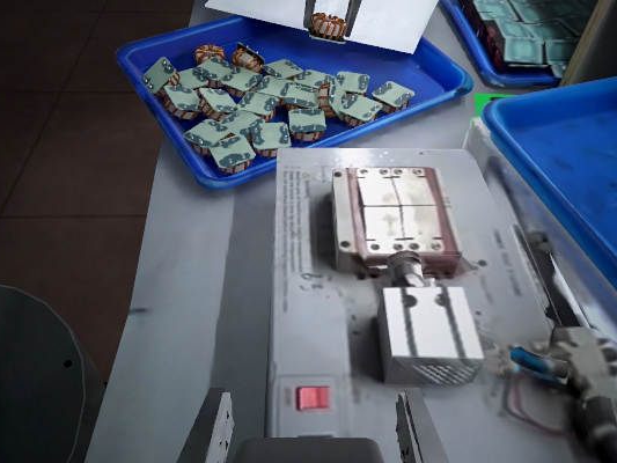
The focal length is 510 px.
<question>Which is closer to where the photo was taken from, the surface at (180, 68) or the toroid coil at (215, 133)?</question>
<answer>The toroid coil at (215, 133).</answer>
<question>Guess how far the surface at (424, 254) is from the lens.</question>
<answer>32.5 centimetres.</answer>
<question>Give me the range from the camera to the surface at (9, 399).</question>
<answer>76.0 centimetres.</answer>
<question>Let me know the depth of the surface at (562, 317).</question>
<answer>32.6 centimetres.</answer>
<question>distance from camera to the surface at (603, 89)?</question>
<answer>45.7 centimetres.</answer>
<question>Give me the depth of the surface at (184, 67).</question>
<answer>58.9 centimetres.</answer>
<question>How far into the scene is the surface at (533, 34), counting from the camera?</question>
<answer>60.4 centimetres.</answer>
